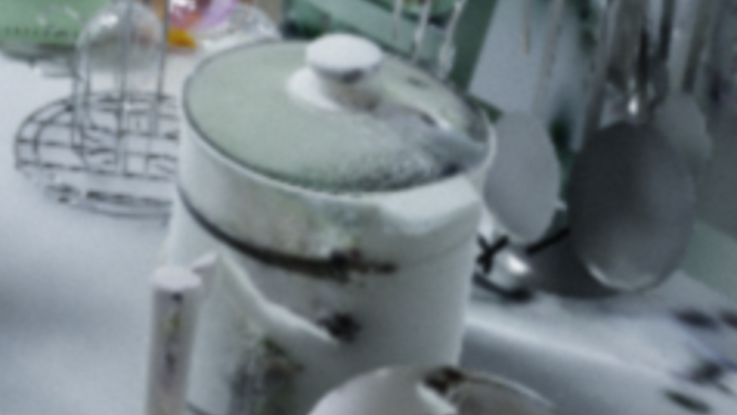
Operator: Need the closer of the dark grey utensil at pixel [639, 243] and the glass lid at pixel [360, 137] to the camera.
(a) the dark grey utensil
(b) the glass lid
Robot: (b) the glass lid
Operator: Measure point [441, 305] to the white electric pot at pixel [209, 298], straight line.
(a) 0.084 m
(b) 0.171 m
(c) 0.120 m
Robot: (c) 0.120 m
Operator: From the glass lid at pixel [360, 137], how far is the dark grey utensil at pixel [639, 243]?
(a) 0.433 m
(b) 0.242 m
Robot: (b) 0.242 m
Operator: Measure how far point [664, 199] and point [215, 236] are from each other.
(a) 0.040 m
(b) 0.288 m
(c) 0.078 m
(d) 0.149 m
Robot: (b) 0.288 m
